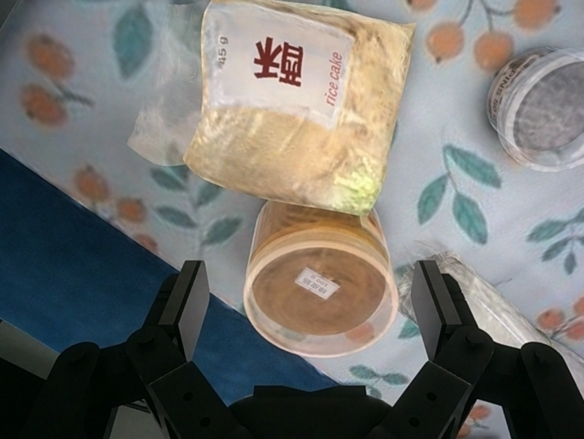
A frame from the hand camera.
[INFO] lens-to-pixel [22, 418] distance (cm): 139.0
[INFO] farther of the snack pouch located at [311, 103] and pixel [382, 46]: pixel [382, 46]
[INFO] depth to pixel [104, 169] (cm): 25.6
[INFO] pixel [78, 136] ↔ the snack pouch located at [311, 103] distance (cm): 15.4
